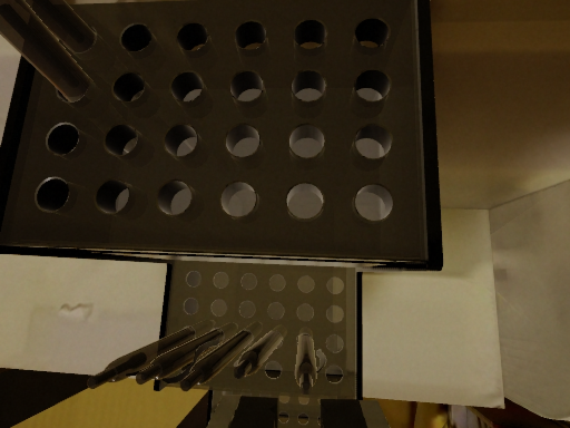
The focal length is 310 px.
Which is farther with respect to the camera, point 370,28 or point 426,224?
point 370,28

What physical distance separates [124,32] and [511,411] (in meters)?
1.131

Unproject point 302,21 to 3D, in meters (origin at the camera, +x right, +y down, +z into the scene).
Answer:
(0.006, -0.065, 0.104)

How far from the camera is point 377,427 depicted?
0.065 metres

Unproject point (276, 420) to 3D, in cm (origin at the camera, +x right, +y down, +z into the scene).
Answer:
(-0.2, 5.0, 7.4)

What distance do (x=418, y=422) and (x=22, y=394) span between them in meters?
1.102

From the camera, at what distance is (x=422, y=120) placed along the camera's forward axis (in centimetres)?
9.1

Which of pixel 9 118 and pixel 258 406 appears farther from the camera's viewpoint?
pixel 9 118

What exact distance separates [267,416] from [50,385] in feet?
3.605

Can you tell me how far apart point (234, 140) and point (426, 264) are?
0.238 ft

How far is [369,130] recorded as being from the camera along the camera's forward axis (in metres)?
0.099

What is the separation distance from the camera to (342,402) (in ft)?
0.247

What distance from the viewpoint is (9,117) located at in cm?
10.2

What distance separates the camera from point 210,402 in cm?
32.3

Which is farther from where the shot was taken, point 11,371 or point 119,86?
point 11,371

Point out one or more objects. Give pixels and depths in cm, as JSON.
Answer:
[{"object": "transparent slender cylinder", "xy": [226, 351], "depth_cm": 16.3}]

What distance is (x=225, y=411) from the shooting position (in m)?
0.071

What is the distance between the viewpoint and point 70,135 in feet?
0.362
